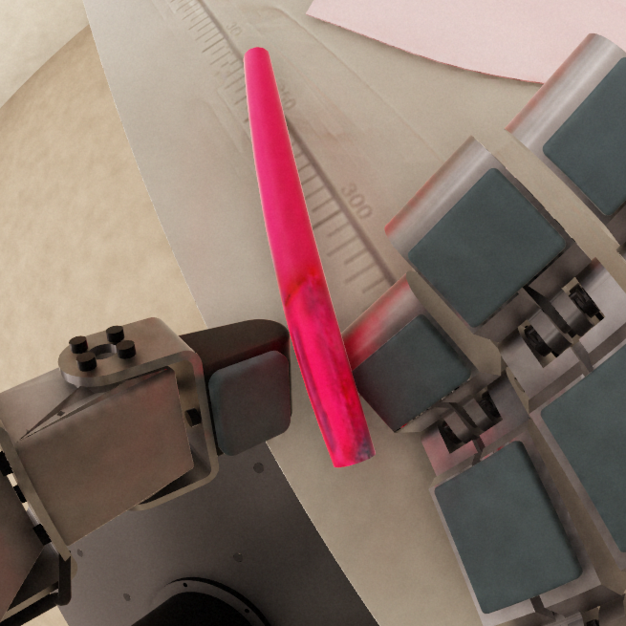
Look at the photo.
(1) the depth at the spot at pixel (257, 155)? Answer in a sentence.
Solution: The spot at pixel (257, 155) sits 10.6 centimeters from the camera.
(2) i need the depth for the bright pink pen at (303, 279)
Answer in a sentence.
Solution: The bright pink pen at (303, 279) is at a depth of 9.2 centimeters.
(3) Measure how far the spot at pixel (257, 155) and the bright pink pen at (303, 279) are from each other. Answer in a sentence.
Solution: Measured in 3D, the distance from the spot at pixel (257, 155) to the bright pink pen at (303, 279) is 3.8 centimeters.
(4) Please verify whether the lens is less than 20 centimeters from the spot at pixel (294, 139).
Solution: yes
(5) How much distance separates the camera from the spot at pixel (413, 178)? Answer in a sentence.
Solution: The distance between the lens and the spot at pixel (413, 178) is 13.0 centimeters.
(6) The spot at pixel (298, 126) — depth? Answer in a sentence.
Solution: The photo places the spot at pixel (298, 126) at a depth of 14.3 centimeters.
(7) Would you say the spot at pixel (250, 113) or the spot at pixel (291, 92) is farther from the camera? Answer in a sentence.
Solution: Comparing the spot at pixel (250, 113) with the spot at pixel (291, 92), the object at greater depth is the spot at pixel (291, 92).
